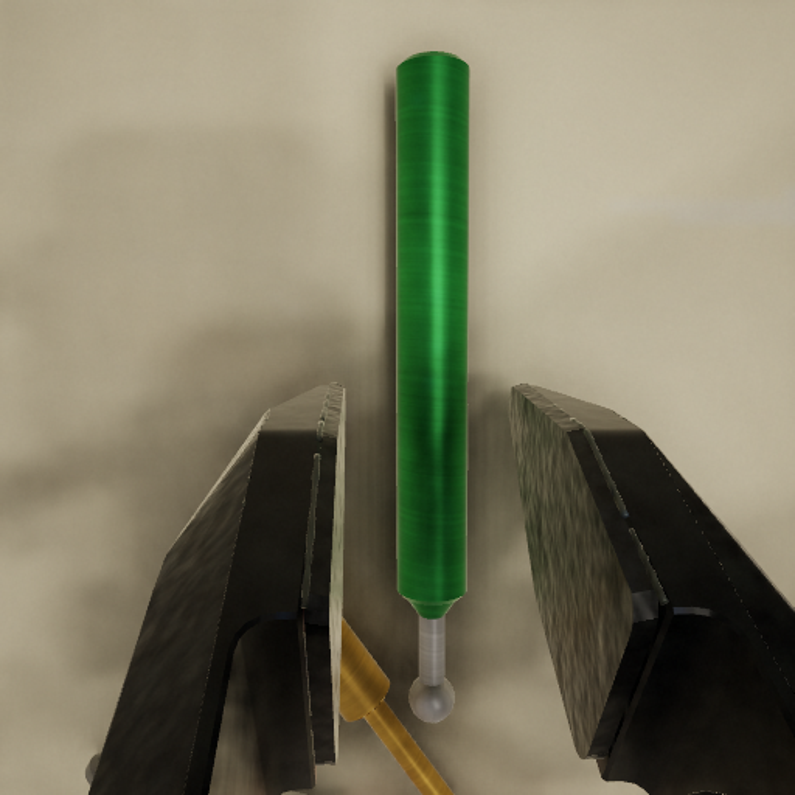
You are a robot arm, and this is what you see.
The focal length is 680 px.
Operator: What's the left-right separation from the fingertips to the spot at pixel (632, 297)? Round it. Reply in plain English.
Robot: It comes to 4 centimeters to the right.
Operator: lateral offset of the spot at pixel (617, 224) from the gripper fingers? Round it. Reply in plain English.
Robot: About 4 centimeters to the right.
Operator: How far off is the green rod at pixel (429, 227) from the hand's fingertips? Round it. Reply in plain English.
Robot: About 3 centimeters from the green rod.
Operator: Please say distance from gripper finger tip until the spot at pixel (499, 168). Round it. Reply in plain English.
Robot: 4 centimeters away.
